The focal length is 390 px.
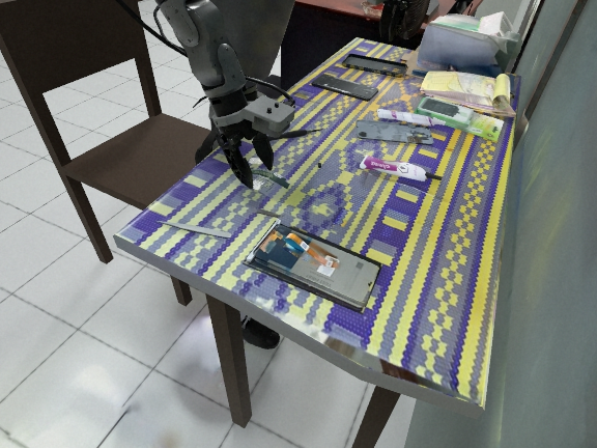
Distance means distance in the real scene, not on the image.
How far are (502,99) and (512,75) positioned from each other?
0.276m

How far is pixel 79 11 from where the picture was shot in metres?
1.090

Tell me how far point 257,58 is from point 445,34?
1.636 feet

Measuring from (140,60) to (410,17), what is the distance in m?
0.903

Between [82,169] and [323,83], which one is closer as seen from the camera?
[323,83]

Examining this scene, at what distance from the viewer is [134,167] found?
1227mm

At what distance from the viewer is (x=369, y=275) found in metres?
0.519

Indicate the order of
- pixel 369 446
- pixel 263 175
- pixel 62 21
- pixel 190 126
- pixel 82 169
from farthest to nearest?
pixel 190 126 > pixel 82 169 > pixel 62 21 > pixel 369 446 > pixel 263 175

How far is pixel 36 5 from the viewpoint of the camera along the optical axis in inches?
39.24

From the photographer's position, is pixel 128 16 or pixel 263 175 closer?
pixel 263 175

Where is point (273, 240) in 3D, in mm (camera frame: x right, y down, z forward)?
(-36, 23, 561)

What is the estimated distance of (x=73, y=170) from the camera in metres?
1.203

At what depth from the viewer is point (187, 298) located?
1379 millimetres

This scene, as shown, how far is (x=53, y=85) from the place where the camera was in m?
1.103

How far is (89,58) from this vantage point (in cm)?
116.4

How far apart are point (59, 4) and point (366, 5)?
4.934 feet

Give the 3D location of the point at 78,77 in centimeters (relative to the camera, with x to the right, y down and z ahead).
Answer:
(-63.6, -42.4, 115.5)
